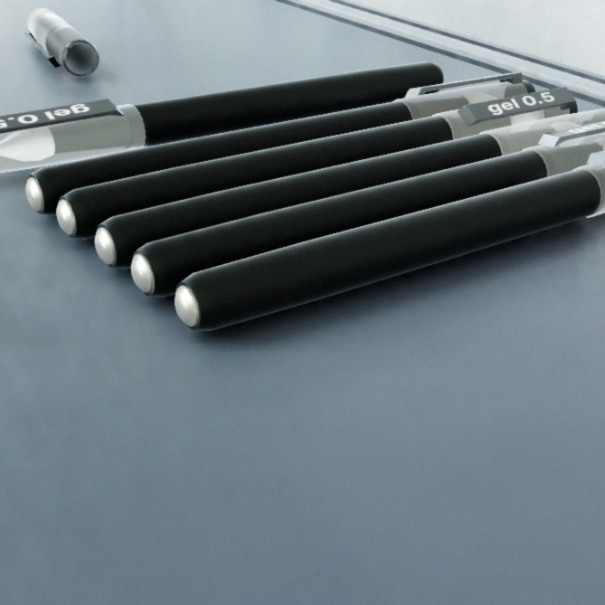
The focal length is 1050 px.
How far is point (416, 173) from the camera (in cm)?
23.4
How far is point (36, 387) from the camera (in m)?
0.162
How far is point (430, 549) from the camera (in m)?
0.132
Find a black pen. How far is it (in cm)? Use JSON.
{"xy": [511, 220], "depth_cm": 21.2}
